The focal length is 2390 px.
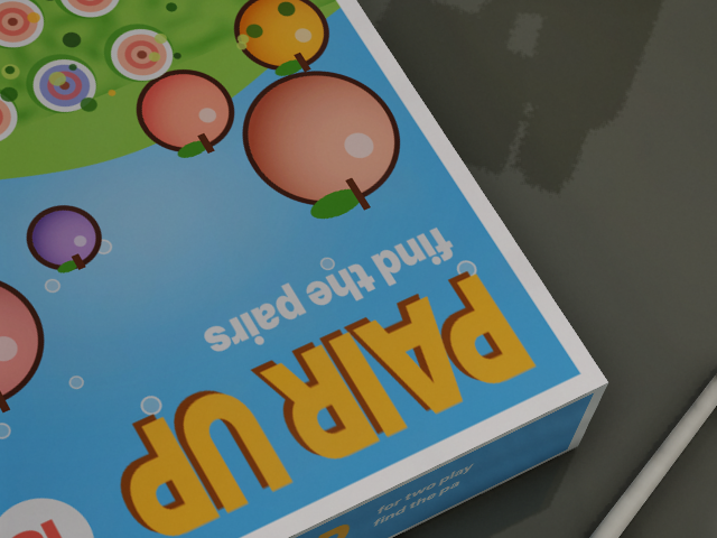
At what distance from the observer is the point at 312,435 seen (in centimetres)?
51.8

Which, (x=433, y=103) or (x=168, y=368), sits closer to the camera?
(x=168, y=368)

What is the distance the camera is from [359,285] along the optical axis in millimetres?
537

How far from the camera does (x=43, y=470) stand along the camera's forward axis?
50.7 cm

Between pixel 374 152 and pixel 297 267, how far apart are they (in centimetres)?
3.6

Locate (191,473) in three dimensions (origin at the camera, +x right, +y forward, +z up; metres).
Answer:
(-0.036, 0.510, -0.044)

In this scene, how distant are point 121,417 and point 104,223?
4.8 cm

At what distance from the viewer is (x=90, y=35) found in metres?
0.561

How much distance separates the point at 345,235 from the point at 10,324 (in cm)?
7.9

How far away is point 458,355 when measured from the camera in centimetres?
53.2

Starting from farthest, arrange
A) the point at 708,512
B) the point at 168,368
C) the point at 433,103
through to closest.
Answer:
1. the point at 433,103
2. the point at 708,512
3. the point at 168,368

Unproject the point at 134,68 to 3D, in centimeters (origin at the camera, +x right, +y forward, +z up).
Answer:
(-5.2, 55.8, 4.7)

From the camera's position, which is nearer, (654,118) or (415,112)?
(415,112)

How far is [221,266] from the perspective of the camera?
1.756 feet

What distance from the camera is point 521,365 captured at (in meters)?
0.532

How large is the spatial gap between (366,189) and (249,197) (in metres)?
0.027

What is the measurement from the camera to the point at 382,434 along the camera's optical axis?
52.0cm

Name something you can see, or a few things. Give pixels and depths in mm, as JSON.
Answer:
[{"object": "chopstick", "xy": [687, 433], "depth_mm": 564}]
